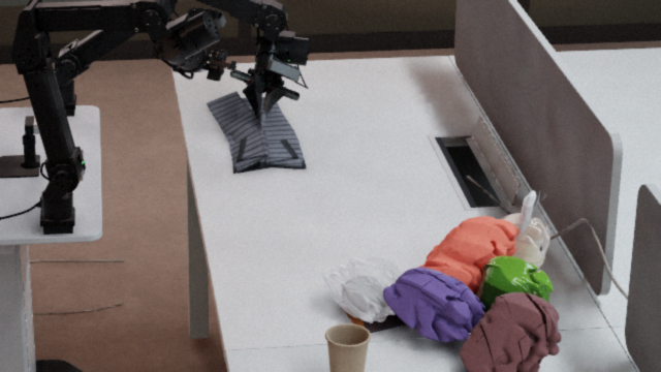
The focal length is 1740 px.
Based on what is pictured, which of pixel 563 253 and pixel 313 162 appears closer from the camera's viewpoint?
pixel 563 253

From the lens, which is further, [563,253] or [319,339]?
[563,253]

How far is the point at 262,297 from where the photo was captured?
3.229 m

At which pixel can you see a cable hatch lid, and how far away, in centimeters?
(506, 183), 366.1 centimeters

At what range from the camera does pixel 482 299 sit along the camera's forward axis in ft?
10.169

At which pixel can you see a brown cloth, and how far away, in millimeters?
[505, 338], 2945 millimeters

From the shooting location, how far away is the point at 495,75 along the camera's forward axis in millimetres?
3893

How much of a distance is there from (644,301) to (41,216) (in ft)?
4.017

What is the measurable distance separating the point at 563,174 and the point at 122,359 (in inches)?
60.87

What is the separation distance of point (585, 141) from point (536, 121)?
0.340 m

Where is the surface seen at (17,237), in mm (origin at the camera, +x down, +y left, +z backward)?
(101, 618, -3428)

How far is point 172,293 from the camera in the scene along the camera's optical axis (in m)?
4.801

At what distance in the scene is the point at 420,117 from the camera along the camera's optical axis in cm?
403.2

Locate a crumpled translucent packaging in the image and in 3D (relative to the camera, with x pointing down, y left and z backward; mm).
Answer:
(371, 306), at (216, -73, -3120)

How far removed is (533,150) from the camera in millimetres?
3601

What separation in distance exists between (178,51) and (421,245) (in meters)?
0.621

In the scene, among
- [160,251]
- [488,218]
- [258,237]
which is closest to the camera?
[488,218]

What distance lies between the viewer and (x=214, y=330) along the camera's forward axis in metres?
4.623

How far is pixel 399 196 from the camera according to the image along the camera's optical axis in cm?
363.7

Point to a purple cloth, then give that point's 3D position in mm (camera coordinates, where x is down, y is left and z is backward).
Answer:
[436, 297], at (194, -185, -3039)

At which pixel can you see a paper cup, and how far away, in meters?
[351, 341], 2.950 meters

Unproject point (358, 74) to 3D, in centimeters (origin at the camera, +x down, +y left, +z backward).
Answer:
(-27.3, -7.0, -427.1)
